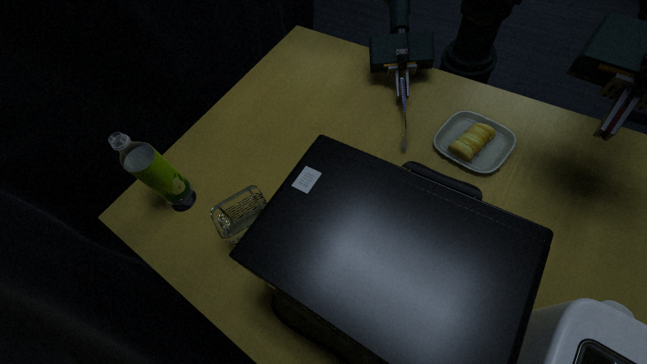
Question: need distance pixel [117, 110] to the yellow bread roll @ [465, 142]
Tell me briefly.
Answer: Best guess: 113.6 cm.

Question: distance camera pixel [517, 268]
Tell me briefly.
Answer: 34.6 cm from the camera.

Question: Find the distance between the silver wire basket @ [249, 216] and the camera. Tell me briefly.
Answer: Somewhere near 64.0 cm.

Question: What's the z-distance of the white plate @ [489, 159] from the camera? Tell me briefly.
Answer: That's 64.0 cm.

Question: Range to the black toaster oven @ [376, 227]? Tell me briefly.
Answer: Estimated at 39.3 cm.

Question: Tell me the distance between the camera and the yellow bread roll @ [465, 142]. Tell me briefly.
Answer: Its depth is about 63.3 cm.

